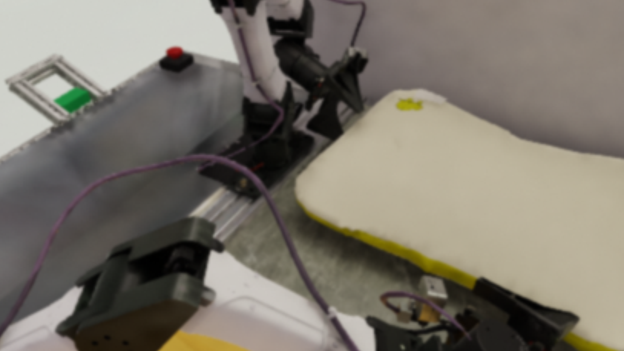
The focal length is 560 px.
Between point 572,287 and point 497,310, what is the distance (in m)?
0.10

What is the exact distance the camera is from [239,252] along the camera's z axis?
86.8 centimetres

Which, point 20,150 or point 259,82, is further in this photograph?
point 20,150

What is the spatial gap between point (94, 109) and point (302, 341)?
95.0 centimetres

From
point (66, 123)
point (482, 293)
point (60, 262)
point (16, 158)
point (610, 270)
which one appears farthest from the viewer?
point (66, 123)

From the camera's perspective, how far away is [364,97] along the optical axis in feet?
3.98

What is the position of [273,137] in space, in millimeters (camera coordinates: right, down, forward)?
(-68, -67, 974)

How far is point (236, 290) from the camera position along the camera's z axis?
44.8 centimetres

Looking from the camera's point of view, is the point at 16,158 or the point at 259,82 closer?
the point at 259,82

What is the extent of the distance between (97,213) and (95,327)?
1.862 feet

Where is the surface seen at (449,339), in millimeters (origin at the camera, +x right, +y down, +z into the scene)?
(160, 191, 648)

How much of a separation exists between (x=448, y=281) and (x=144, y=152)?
0.63 meters

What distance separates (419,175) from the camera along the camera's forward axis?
0.84 metres

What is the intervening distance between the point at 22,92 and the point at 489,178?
39.33 inches

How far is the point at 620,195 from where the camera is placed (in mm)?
786

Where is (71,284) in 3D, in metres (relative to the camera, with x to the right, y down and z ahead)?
(-0.367, 0.166, 0.829)

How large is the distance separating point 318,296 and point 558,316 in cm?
31.1

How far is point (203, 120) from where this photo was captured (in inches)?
46.14

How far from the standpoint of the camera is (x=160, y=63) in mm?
1359

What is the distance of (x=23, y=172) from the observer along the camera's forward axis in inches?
41.83

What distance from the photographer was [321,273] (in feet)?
2.70

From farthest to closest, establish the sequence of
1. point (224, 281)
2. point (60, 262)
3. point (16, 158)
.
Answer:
point (16, 158) > point (60, 262) > point (224, 281)

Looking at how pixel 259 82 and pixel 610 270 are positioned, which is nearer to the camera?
pixel 610 270
